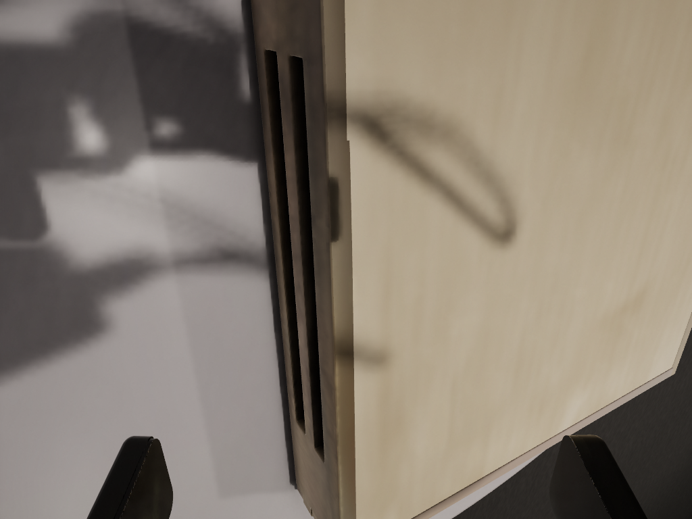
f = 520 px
Operator: How far is the surface at (555,400) beyond where the jaws currently end, along the gripper axis (mm)? Just the number.
Robot: 138
Operator: How far does the hand have to reach forward to get level with the surface at (430,12) (mm)? Just the number.
Robot: 83
Operator: lateral delta fingertips to the surface at (555,400)
[mm] Just the number. Positive means right.
Robot: +118
Operator: For alignment with the surface at (430,12), what lateral step should the arm take (mm)? Just the number. Count right as positive.
Robot: +22
Operator: After going 30 mm forward, am I still short of the surface at (6,338)? (yes/no)
Robot: yes
Operator: Which way is the surface at (6,338), left or right of the gripper jaws?
Robot: left
